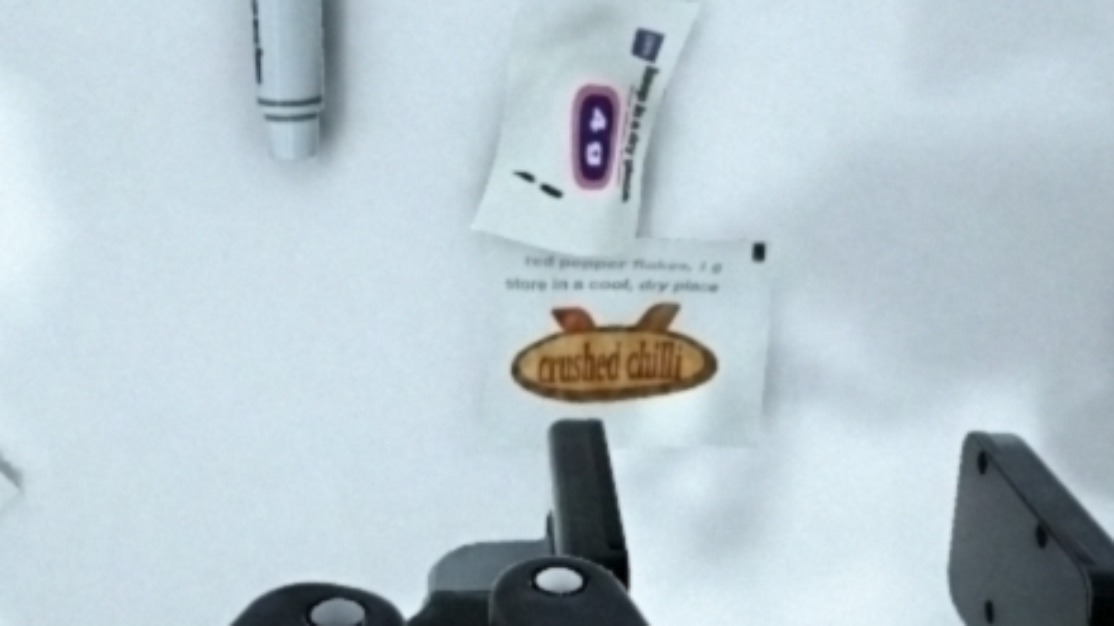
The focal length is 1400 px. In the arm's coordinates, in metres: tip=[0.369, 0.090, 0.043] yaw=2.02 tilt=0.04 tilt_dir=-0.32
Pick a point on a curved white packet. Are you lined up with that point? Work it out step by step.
Curved white packet: at (560, 77)
Spot straight below the gripper: (678, 208)
Error right in the picture: about -0.025 m
Error up in the picture: about 0.029 m
Picture right, in the arm's axes = (cos(yaw), sin(yaw)) = (cos(2.02), sin(2.02)) = (-0.434, 0.901)
Picture up, in the arm's axes = (-sin(yaw), cos(yaw)) = (-0.901, -0.434)
Move = error right * picture right + error up * picture up = -0.025 * (-0.434, 0.901) + 0.029 * (-0.901, -0.434) = (-0.015, -0.035) m
Goal = tip + move = (0.369, 0.090) + (-0.015, -0.035) = (0.354, 0.055) m
Length of the move = sqrt((-0.015)^2 + (-0.035)^2) = 0.038 m
Lined up (within 0.02 m)? 0.038 >= 0.02, so no
